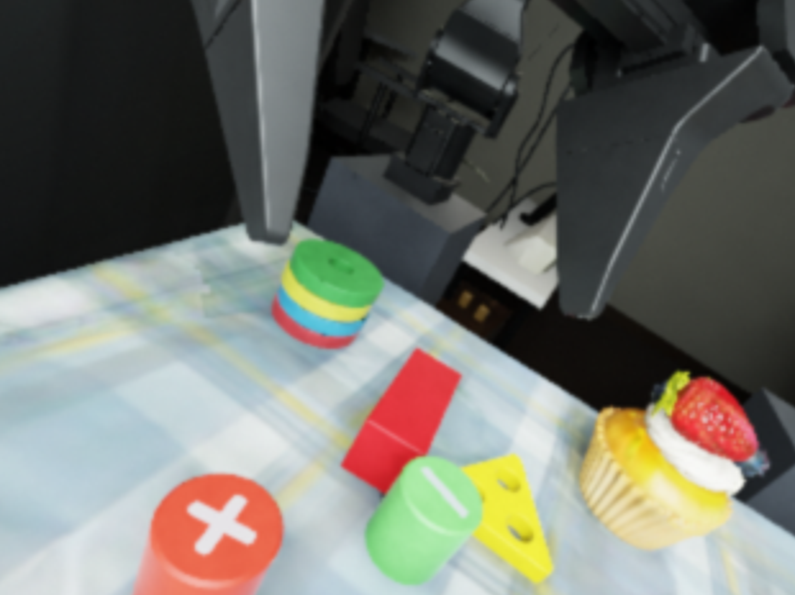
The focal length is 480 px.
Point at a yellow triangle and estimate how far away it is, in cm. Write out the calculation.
Position in the image: (496, 501)
Edge pixels: (487, 461), (518, 571)
Apparent span = √((518 - 487)² + (571 - 461)²) = 114 px
True span ≈ 4.3 cm
Distance from the camera = focal length × true span / apparent span = 480 × 4.3 / 114 = 18.1 cm
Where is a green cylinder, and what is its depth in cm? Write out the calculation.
Position in the image: (411, 509)
Edge pixels: (377, 569), (463, 472)
Apparent span = √((463 - 377)² + (569 - 472)²) = 130 px
True span ≈ 3.9 cm
Distance from the camera = focal length × true span / apparent span = 480 × 3.9 / 130 = 14.4 cm
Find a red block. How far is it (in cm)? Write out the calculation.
Position in the image: (409, 421)
Edge pixels: (375, 405), (433, 440)
Apparent span = √((433 - 375)² + (440 - 405)²) = 68 px
True span ≈ 2.4 cm
Distance from the camera = focal length × true span / apparent span = 480 × 2.4 / 68 = 16.9 cm
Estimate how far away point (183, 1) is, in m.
0.619
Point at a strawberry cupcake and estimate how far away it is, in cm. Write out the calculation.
Position in the image: (670, 496)
Edge pixels: (587, 504), (751, 423)
Apparent span = √((751 - 587)² + (504 - 423)²) = 183 px
True span ≈ 7.4 cm
Distance from the camera = focal length × true span / apparent span = 480 × 7.4 / 183 = 19.4 cm
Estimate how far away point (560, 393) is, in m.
0.293
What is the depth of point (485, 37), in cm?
39.0
